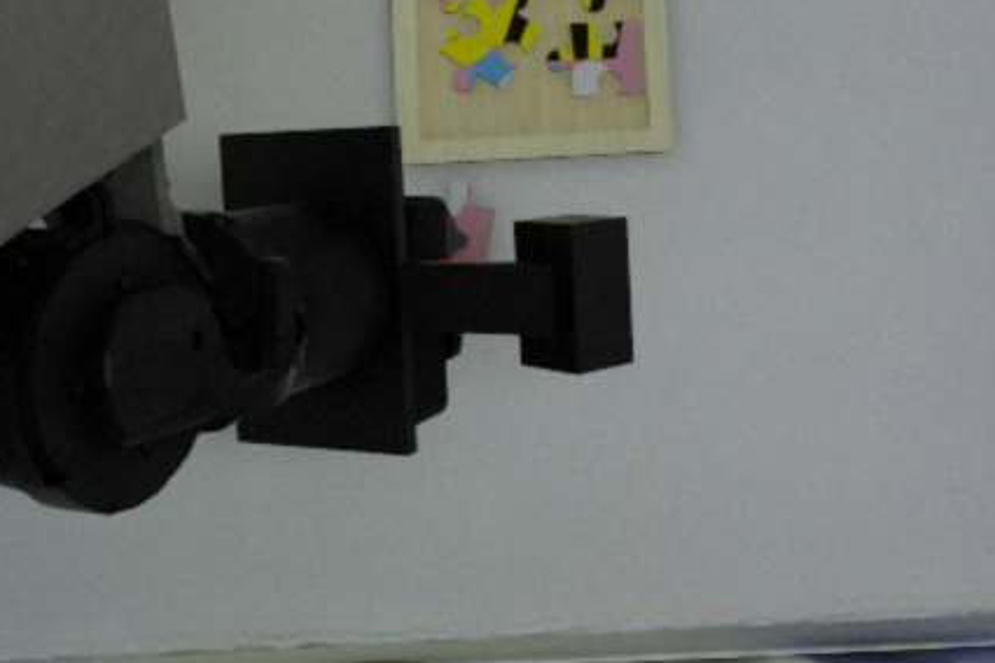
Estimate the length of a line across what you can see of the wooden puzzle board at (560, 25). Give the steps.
True span ≈ 10.8 cm
Endpoints: (392, 34), (665, 20)
Span in the image = √((665 − 392)² + (34 − 20)²) = 273 px
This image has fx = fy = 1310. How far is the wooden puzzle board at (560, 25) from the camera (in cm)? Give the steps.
Depth = focal length × true span / span in the image = 1310 × 10.8 / 273 = 51.8 cm
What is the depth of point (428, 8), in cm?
52.4
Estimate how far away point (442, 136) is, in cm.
51.6
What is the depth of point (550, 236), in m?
0.368
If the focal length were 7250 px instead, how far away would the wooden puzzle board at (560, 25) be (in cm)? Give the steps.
Depth = focal length × true span / span in the image = 7250 × 10.8 / 273 = 286.8 cm
